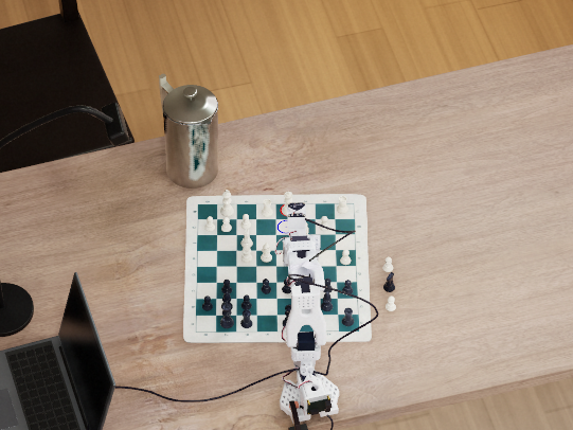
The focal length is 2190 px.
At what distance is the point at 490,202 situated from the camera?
430.9cm

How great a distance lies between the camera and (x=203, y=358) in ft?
13.357

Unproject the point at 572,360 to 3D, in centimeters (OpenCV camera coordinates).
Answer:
(53.0, 27.0, 407.5)

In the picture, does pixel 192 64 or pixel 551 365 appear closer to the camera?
pixel 551 365

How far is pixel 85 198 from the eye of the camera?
430.8 centimetres

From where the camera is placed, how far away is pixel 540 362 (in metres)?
4.072

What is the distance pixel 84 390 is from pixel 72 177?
0.551m

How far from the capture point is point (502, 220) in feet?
14.046

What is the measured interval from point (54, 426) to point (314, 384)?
475 millimetres

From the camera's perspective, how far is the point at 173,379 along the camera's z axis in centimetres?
404.1

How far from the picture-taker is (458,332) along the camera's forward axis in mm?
4114

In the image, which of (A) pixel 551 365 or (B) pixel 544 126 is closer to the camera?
(A) pixel 551 365

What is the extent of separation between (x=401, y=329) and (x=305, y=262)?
305 millimetres

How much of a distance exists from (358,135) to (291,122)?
0.454 ft

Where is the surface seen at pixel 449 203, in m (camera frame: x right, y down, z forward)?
(0.320, -0.022, 4.307)

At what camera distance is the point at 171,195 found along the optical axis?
431.5 centimetres

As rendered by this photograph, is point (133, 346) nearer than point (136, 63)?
Yes
